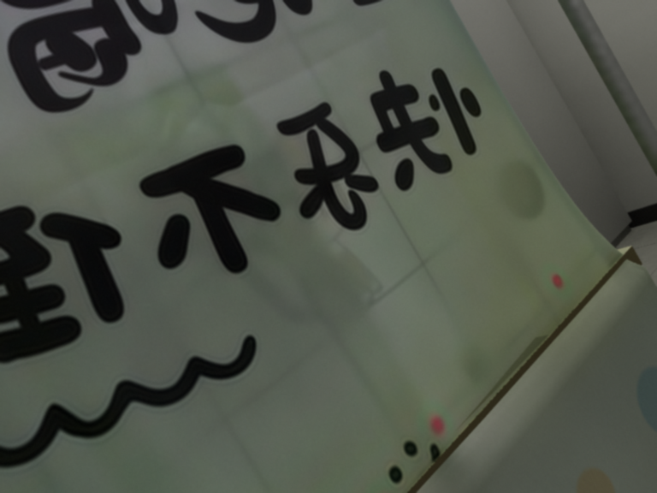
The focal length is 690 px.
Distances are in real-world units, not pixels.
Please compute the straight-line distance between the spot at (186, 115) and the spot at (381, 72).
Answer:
~216 mm
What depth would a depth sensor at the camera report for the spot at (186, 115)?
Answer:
~529 mm
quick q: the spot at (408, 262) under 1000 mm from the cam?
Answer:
yes
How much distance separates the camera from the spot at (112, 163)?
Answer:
~494 mm
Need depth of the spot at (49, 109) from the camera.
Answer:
~480 mm
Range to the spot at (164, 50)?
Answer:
~528 mm
